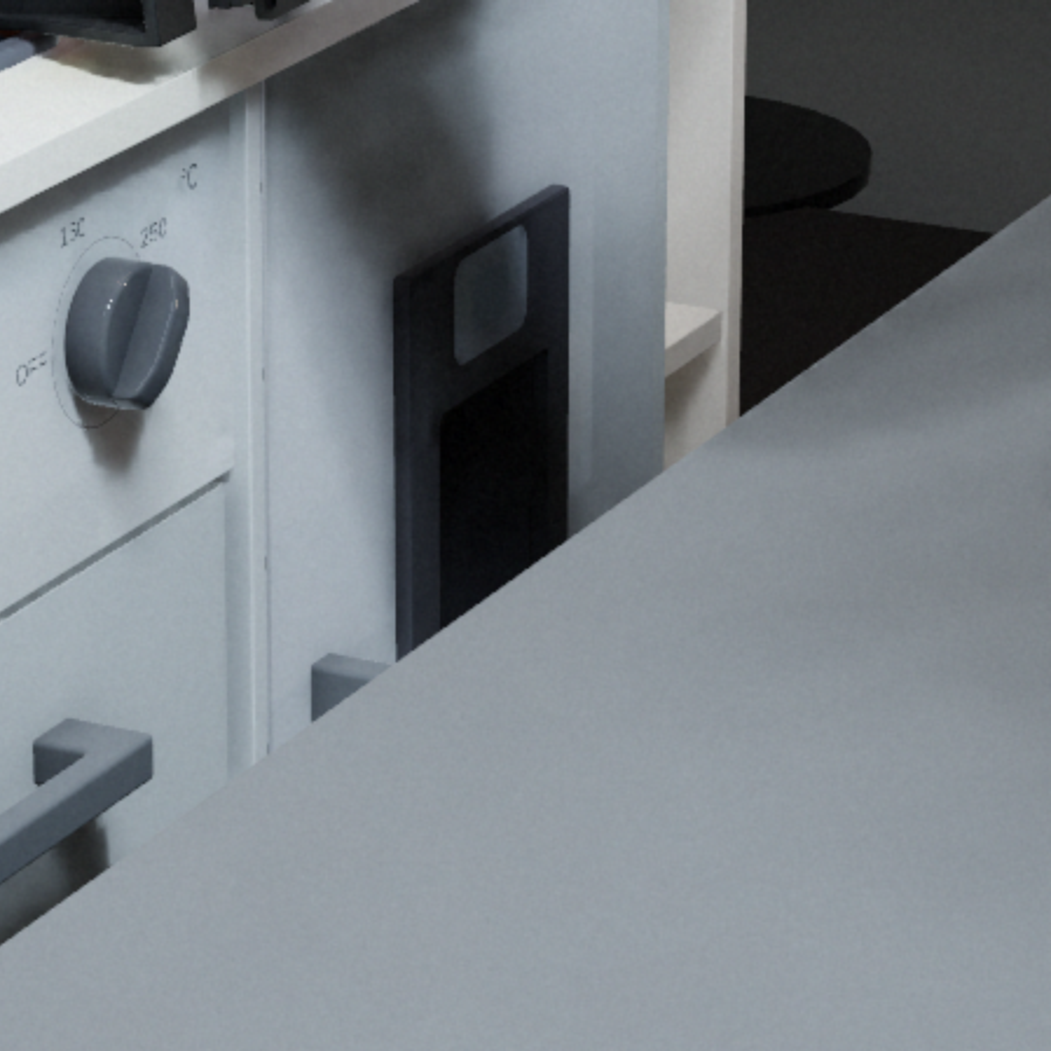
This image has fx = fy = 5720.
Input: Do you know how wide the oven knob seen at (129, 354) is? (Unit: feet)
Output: 0.1 feet
